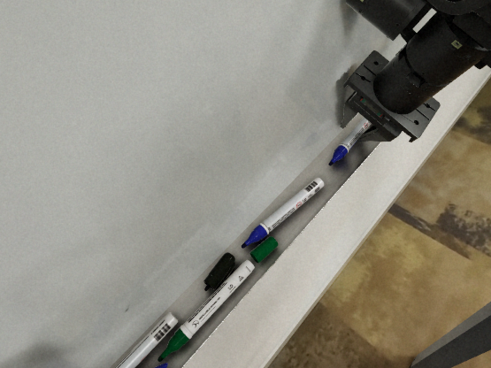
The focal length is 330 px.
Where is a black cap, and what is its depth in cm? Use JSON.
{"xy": [217, 271], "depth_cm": 36.0}
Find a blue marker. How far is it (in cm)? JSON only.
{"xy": [352, 135], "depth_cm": 45.4}
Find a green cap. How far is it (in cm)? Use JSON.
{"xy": [267, 244], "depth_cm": 37.2}
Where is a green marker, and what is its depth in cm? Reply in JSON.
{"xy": [188, 332], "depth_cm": 32.8}
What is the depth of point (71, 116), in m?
0.178
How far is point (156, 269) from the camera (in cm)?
30.3
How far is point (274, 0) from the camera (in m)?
0.249
